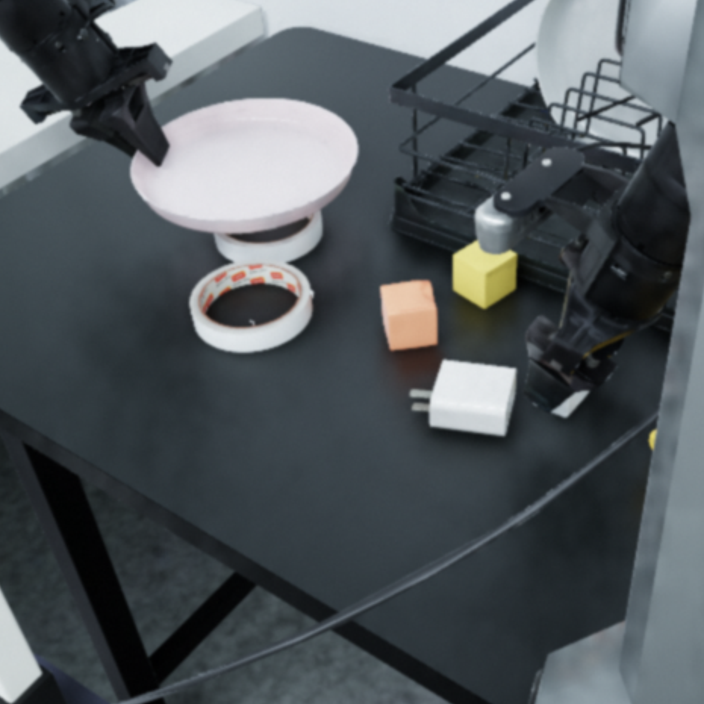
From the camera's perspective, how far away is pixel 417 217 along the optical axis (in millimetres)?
871

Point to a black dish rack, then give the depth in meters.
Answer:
(507, 130), 0.760 meters

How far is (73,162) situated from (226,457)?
0.437 m

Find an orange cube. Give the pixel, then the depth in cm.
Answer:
(409, 318), 76.0 cm

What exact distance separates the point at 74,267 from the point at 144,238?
0.064 m

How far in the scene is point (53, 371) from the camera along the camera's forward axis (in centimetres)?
79.2

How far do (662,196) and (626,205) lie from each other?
0.031 metres

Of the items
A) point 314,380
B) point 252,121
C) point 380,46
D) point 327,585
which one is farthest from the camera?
point 380,46

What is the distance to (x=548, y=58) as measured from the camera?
3.001ft

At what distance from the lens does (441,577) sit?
621 millimetres

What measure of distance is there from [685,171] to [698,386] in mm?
55

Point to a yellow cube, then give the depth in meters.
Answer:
(492, 280), 0.794 meters

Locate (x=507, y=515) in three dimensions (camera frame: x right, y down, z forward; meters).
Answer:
(0.097, 0.101, 0.653)

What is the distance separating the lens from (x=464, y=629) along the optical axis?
0.593 metres

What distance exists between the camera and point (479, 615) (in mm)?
599

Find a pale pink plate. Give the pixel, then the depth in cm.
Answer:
(236, 168), 89.2 cm

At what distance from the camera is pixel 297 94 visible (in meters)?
1.088

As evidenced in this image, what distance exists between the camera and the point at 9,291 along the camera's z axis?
87.2 centimetres

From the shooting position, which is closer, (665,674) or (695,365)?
(695,365)

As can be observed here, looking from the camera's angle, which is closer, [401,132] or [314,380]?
[314,380]

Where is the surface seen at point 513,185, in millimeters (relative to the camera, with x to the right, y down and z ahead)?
(94, -97, 620)
